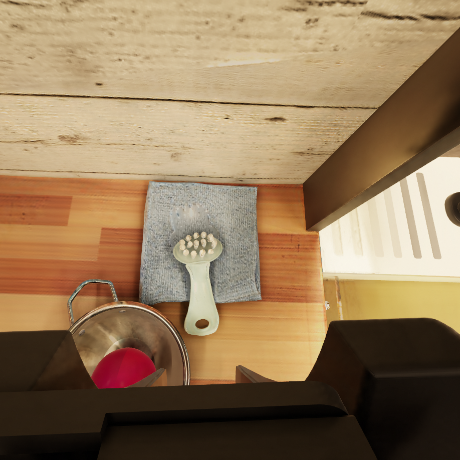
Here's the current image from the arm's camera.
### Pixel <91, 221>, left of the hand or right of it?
left

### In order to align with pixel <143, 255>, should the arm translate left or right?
left

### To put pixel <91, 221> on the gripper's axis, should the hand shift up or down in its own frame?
up

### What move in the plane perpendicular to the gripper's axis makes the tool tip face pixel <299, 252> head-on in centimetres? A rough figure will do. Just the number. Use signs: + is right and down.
+9, -1

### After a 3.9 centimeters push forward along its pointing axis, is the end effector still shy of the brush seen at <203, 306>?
Yes.

